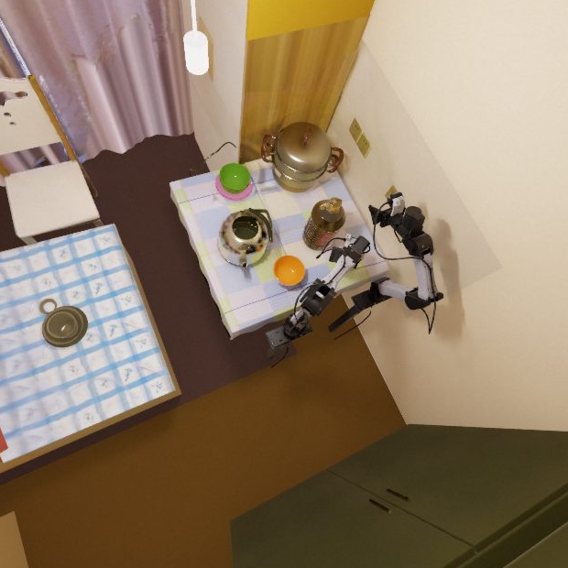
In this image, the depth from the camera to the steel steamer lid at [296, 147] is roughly 5.8 ft.
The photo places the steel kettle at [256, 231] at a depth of 6.3 ft.
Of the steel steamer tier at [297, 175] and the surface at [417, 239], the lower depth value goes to the surface at [417, 239].
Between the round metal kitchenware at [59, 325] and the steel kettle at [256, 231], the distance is 3.4 ft.
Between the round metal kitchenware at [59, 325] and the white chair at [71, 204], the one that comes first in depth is the round metal kitchenware.
